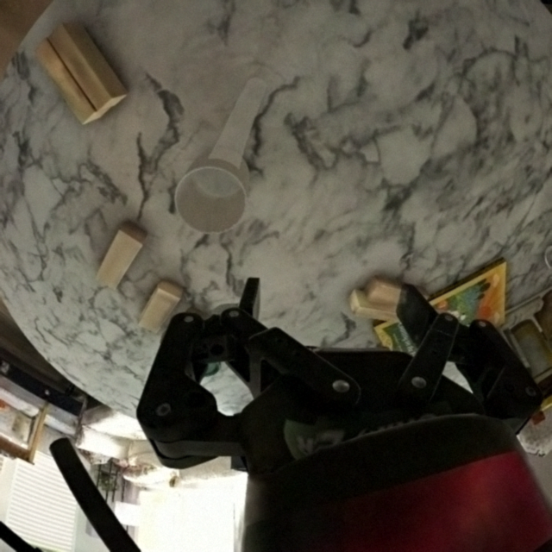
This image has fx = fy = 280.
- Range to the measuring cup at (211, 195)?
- about 20.8 centimetres
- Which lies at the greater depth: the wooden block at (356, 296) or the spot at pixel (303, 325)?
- the spot at pixel (303, 325)
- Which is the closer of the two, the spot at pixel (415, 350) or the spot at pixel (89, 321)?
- the spot at pixel (89, 321)
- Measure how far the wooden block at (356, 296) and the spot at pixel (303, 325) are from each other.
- about 7.8 centimetres
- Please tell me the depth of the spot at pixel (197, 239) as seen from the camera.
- about 23.7 centimetres
